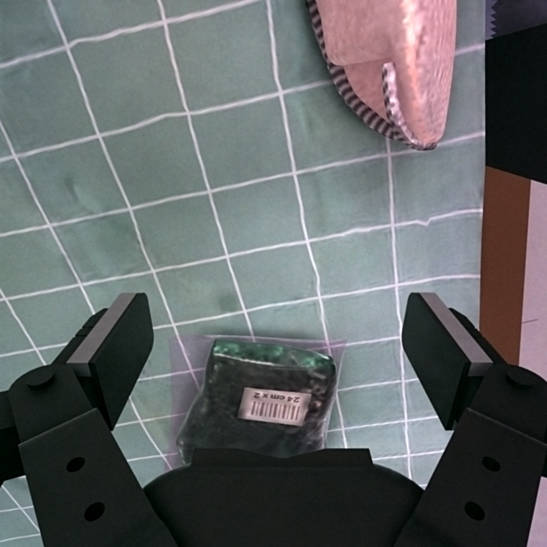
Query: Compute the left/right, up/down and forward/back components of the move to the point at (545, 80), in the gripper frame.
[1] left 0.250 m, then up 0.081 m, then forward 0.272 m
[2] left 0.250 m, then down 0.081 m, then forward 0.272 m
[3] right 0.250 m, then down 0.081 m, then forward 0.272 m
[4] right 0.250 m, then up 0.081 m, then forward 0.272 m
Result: [4] right 0.250 m, then up 0.081 m, then forward 0.272 m
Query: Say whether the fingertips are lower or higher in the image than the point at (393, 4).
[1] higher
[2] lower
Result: [2] lower
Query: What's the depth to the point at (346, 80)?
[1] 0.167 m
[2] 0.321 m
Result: [1] 0.167 m
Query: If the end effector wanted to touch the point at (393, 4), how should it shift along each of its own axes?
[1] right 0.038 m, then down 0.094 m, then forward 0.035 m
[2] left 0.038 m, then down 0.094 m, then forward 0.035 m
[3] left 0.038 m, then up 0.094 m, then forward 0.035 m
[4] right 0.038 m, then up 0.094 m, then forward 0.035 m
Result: [4] right 0.038 m, then up 0.094 m, then forward 0.035 m
